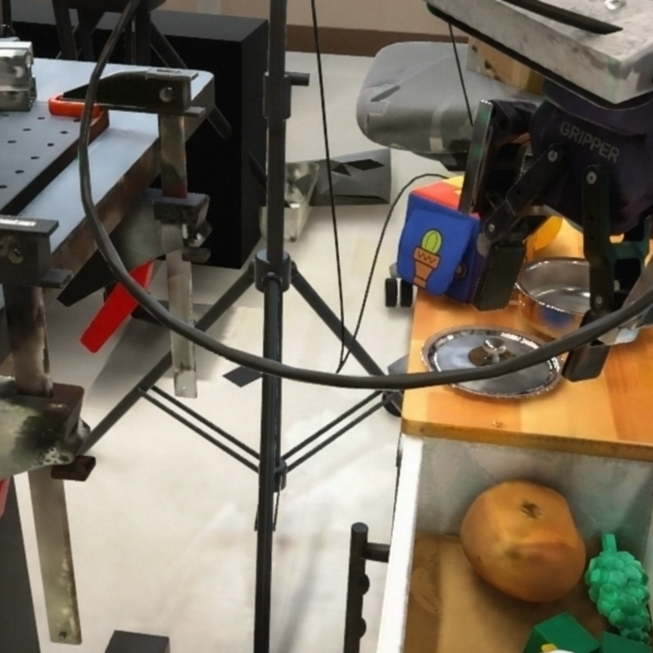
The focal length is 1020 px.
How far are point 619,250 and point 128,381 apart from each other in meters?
1.384

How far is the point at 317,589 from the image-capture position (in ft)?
4.359

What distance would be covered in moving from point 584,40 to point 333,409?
1.379 meters

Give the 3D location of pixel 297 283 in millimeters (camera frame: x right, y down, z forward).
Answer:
(-37, -54, 1272)

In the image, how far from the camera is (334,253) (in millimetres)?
2255

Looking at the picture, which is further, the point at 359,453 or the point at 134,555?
the point at 359,453

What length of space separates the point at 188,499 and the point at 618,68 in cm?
123.1

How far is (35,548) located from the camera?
4.513ft

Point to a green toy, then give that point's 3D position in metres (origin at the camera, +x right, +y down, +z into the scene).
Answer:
[614,583], at (0.178, 0.159, 0.630)

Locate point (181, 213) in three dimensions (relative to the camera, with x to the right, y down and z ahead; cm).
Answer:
(-10.3, -8.0, 71.8)

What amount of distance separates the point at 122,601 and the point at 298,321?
2.587 feet

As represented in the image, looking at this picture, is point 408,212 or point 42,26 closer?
point 408,212

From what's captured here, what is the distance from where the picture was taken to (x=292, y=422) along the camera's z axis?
1.665 metres

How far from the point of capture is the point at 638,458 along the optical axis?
2.106ft

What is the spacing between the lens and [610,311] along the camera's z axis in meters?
0.461

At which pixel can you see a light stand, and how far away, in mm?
(264, 272), 1232 mm

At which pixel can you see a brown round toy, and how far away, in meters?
(528, 543), 0.610 meters

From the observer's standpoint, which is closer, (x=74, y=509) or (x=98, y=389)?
(x=74, y=509)

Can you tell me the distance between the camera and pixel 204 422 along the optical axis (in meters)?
1.407

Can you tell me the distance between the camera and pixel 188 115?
0.693 meters
